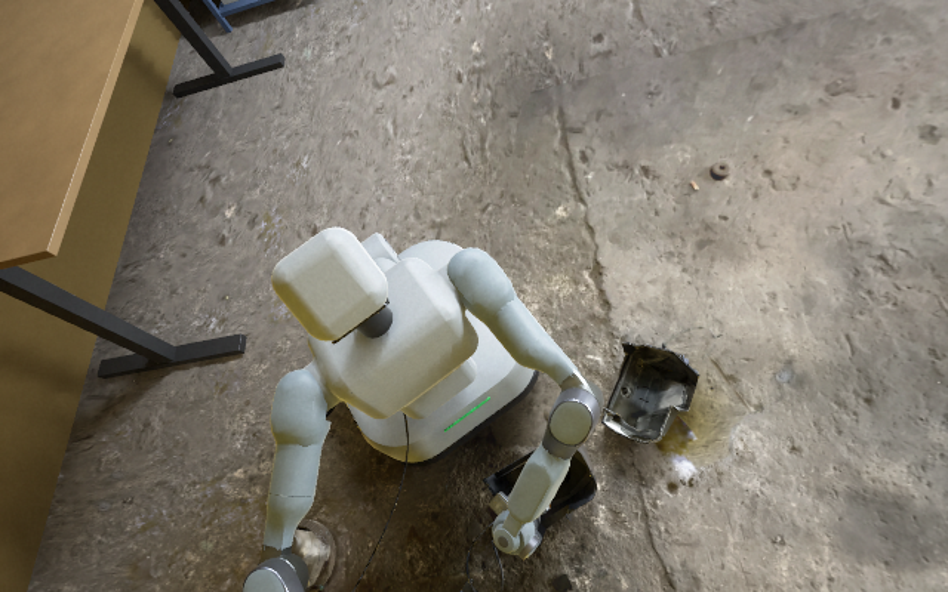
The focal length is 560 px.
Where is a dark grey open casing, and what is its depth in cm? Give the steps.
Position in the image: (665, 364)
Edges: (636, 441), (664, 349)
Apparent size = √((664 - 636)² + (441 - 349)²) = 96 px
Actual size ≈ 27.7 cm
Depth = focal length × actual size / apparent size = 560 × 27.7 / 96 = 161.6 cm
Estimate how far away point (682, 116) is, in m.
2.11
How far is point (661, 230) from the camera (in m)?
1.91
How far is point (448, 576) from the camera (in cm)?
160.1
